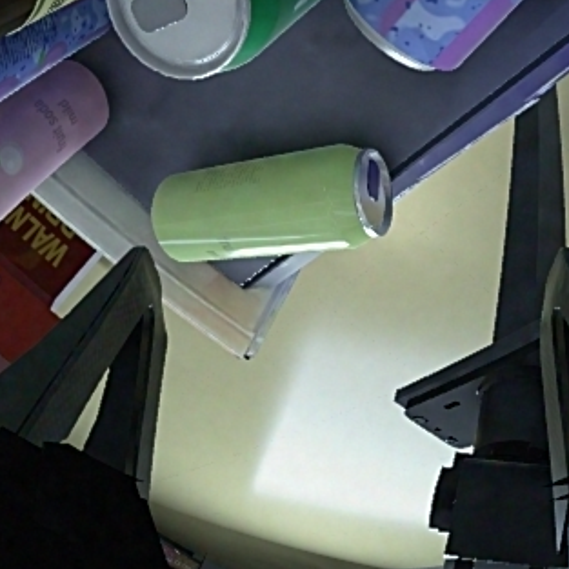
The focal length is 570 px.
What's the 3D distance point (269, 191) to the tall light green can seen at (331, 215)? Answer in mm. Roughly 38 millimetres.
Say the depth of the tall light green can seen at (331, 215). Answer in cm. Roughly 28.7 centimetres.
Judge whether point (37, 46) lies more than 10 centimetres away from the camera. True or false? True.
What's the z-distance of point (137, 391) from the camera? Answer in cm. Roughly 11.4 centimetres.
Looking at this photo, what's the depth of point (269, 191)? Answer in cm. Roughly 30.2 centimetres.
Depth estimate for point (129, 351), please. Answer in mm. Roughly 115 millimetres.
